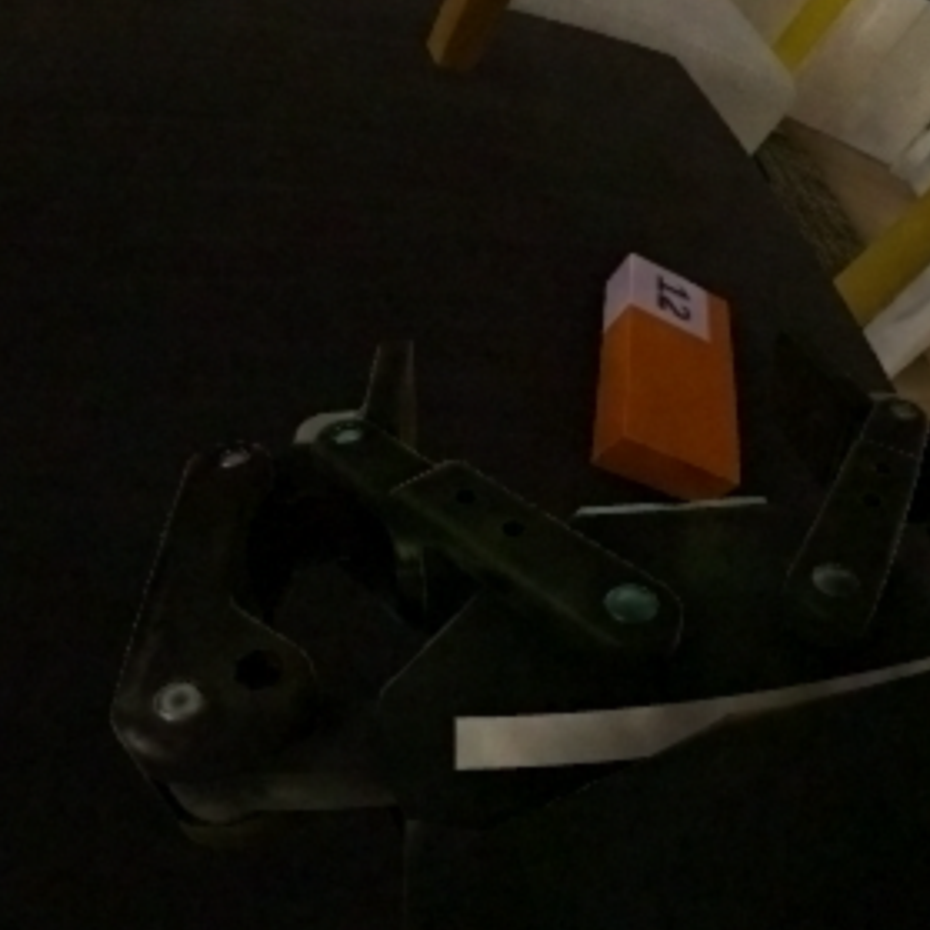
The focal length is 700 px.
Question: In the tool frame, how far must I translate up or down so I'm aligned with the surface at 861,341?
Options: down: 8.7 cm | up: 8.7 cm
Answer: down: 8.7 cm

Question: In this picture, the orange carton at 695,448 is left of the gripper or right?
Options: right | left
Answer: right

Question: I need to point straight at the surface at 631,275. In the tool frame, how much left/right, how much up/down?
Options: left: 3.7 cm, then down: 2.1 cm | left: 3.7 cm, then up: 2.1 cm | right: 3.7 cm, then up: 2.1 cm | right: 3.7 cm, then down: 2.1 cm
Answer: right: 3.7 cm, then down: 2.1 cm

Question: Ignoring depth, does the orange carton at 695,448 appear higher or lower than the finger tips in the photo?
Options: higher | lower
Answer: lower

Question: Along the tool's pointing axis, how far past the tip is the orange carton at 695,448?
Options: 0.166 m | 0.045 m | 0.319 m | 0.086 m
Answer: 0.045 m

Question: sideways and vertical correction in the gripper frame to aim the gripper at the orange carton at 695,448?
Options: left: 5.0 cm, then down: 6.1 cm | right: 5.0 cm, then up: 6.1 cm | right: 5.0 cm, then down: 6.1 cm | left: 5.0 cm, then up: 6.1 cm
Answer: right: 5.0 cm, then down: 6.1 cm

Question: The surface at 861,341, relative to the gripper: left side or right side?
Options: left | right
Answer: right

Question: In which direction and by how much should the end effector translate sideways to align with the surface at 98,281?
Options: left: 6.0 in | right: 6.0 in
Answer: left: 6.0 in

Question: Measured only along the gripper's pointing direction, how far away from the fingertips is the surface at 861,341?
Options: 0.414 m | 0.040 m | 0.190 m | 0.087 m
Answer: 0.190 m

